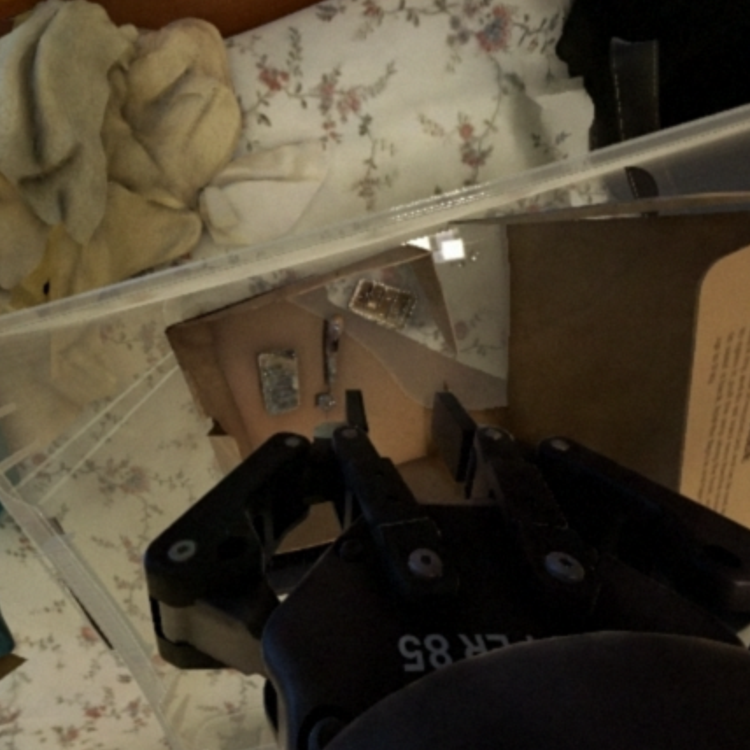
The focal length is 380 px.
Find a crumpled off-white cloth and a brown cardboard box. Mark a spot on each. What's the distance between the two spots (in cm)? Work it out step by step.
Crumpled off-white cloth: pixel (247, 204), depth ≈ 39.6 cm
Brown cardboard box: pixel (631, 328), depth ≈ 33.7 cm
Offset across the image ≈ 37.4 cm
Depth offset = 39.6 - 33.7 = 5.9 cm
Total distance = √(offset across the image² + depth offset²) = √(37.4² + 5.9²) = 37.9 cm
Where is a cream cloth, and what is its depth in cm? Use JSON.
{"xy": [60, 198], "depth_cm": 28.2}
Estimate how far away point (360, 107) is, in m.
0.396
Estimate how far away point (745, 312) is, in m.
0.216
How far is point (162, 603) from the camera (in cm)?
7.7
